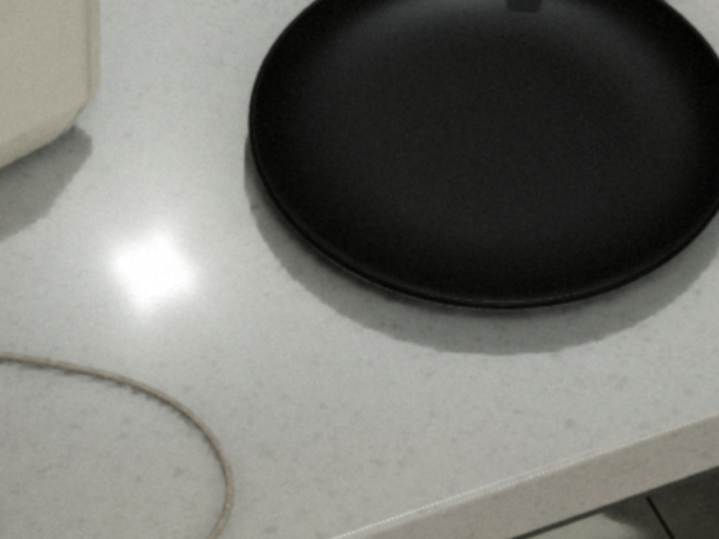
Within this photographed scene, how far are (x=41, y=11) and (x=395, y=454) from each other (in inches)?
8.93

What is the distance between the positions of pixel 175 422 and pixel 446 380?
108 mm

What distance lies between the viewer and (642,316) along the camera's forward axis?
1518mm

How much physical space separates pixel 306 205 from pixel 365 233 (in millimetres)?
27

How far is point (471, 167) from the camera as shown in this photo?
155.9 centimetres

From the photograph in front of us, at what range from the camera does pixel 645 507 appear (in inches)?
99.61

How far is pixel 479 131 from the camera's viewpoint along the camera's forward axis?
157.3 centimetres

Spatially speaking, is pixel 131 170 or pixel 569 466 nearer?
pixel 569 466

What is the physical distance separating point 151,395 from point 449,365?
0.118 metres

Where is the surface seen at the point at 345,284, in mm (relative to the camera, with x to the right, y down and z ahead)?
(-5, 6, 1528)

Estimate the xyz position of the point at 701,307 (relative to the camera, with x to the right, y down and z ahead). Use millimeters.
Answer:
(137, 15, 1522)

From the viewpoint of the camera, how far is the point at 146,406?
1.486m

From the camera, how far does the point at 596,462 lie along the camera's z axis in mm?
1476

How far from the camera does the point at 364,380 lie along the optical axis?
1495 millimetres

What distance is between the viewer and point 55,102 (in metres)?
1.546

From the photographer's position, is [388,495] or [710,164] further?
[710,164]
